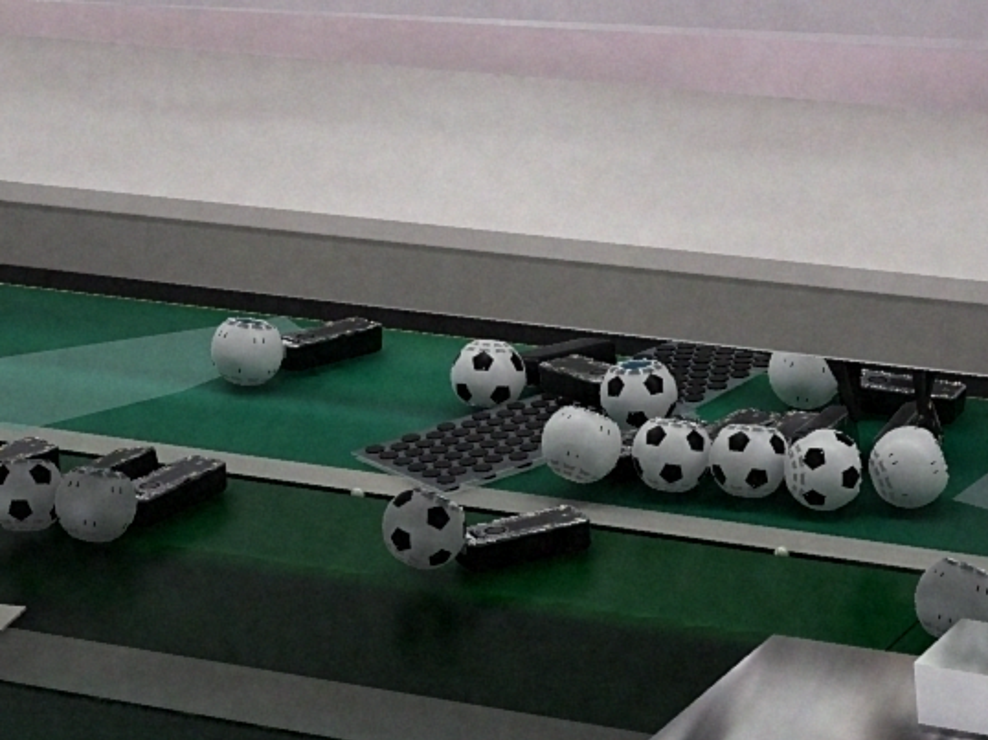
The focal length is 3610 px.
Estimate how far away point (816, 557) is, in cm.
284.4
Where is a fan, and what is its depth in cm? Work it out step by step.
Position in the image: (897, 448)
Opposite edges: (869, 460), (940, 451)
Size in pixels = sqrt((940 - 869)^2 + (460 - 451)^2) = 72 px
Real size ≈ 5.8 cm
Depth = focal length * real size / size in pixels = 3610 * 5.8 / 72 = 290.8 cm
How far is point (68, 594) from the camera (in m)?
2.83
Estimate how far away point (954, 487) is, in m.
2.97
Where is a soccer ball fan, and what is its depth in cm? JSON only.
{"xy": [408, 516], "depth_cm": 278.9}
